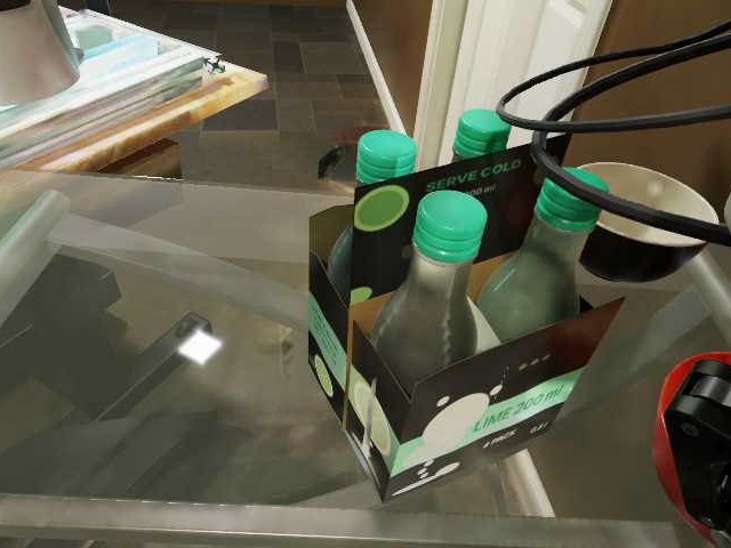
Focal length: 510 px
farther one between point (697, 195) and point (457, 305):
Point (697, 195)
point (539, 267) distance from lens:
9 inches
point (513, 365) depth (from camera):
9 inches
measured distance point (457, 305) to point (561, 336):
2 inches
